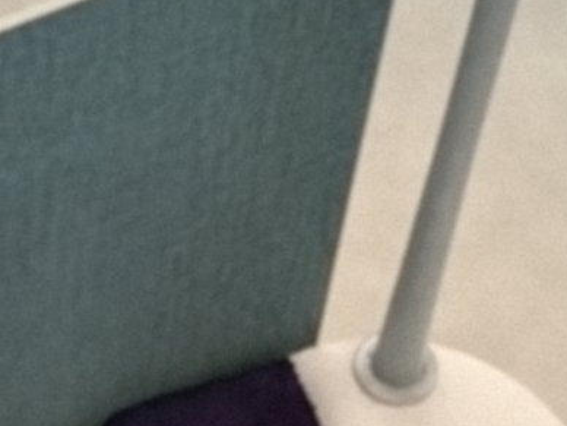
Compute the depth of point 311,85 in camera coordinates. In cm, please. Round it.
about 83 centimeters

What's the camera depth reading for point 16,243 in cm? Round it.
about 80 centimeters

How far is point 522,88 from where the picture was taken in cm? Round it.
about 195 centimeters

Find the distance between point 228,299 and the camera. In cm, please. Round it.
about 93 centimeters

